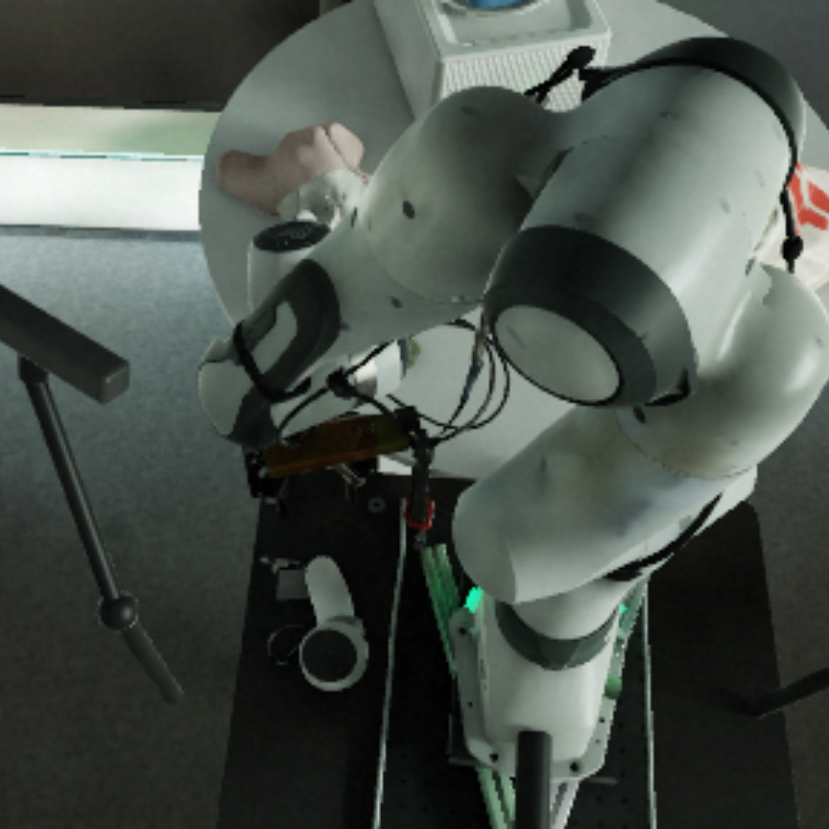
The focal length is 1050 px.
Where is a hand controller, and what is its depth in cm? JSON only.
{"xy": [326, 657], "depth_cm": 111.8}
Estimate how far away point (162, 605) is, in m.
2.022
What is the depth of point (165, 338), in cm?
233.9
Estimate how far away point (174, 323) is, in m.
2.359
